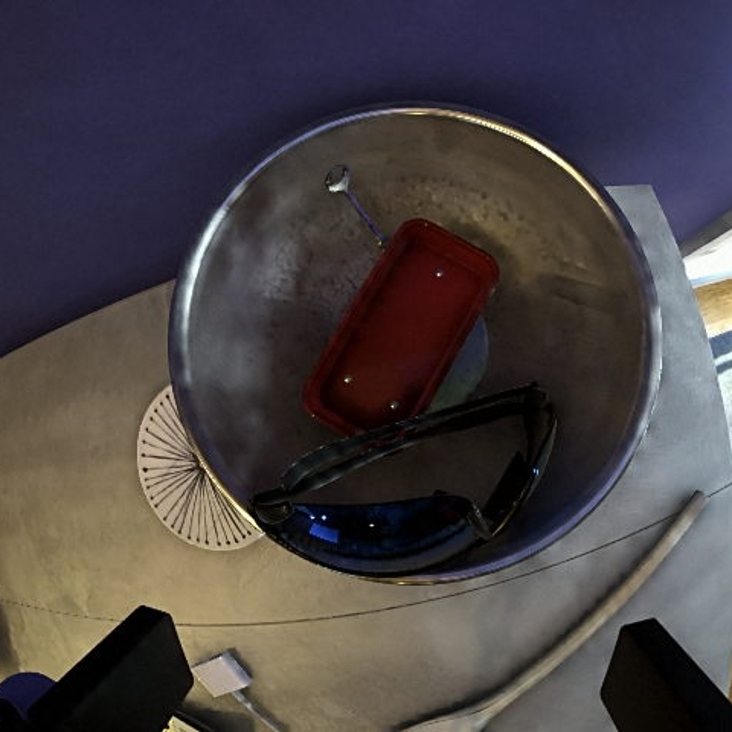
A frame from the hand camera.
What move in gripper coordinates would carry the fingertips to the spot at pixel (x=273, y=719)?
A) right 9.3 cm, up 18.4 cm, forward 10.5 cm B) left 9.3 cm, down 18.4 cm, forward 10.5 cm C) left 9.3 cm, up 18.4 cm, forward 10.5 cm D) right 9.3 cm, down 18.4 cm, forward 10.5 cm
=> B
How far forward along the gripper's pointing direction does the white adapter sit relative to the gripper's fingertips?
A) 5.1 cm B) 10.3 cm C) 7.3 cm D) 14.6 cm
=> B
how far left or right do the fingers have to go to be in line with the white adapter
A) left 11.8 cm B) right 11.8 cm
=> A
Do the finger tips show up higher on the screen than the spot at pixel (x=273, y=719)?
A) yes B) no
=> A
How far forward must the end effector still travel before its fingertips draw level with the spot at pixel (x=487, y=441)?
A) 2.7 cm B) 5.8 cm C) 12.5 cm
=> C
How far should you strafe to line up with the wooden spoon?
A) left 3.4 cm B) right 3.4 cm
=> B
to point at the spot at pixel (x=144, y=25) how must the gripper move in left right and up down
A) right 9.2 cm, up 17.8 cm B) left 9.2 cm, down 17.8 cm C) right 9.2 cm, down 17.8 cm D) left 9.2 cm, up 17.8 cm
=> D
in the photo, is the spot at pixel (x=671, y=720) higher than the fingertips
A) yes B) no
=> B
